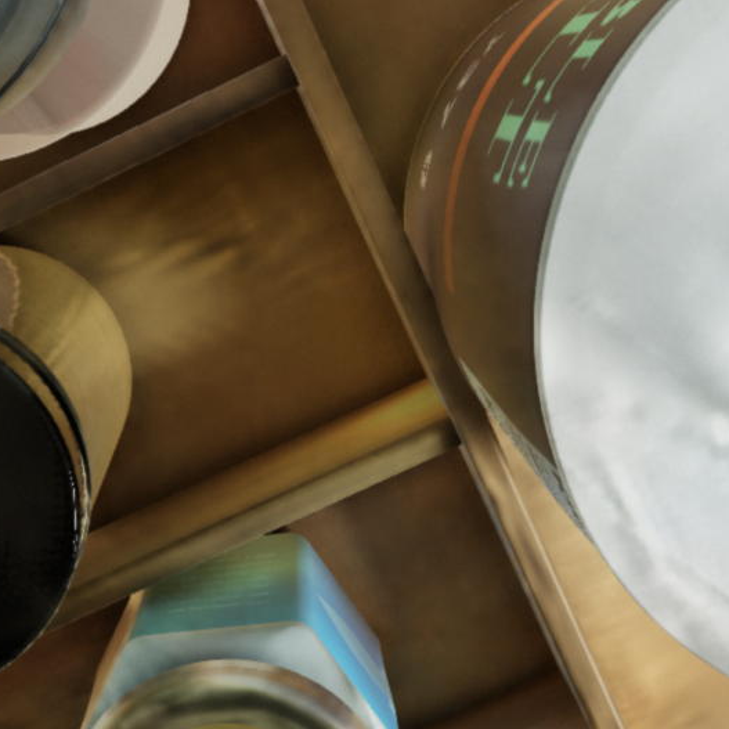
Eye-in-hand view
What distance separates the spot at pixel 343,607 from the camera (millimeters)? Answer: 296
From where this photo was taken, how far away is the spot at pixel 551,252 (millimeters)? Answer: 163
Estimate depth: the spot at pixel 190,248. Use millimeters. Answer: 300
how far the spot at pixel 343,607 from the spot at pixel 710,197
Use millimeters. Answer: 150
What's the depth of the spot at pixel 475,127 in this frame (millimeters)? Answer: 235
